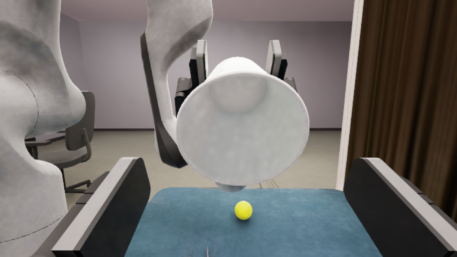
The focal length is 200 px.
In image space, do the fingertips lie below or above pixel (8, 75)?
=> below
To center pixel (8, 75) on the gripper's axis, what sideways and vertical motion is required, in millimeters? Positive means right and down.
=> (-326, +18)
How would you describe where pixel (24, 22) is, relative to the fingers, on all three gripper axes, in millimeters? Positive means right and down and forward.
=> (-277, -50, +226)
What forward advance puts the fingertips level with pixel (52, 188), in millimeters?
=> 165
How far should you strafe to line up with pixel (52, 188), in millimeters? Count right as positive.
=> -300
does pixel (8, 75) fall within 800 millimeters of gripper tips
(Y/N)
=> Y
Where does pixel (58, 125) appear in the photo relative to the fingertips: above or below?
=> above
